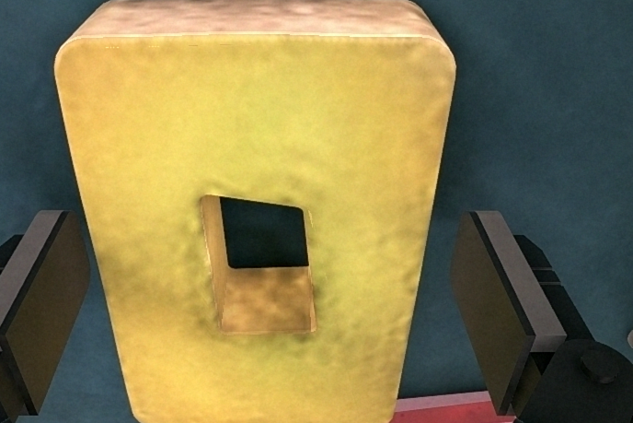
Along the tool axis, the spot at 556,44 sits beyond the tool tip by 0.009 m.
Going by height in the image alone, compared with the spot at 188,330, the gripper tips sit higher.
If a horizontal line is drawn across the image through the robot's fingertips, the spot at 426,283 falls below it.
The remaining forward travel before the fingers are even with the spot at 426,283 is 0.009 m.
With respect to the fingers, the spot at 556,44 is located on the right.
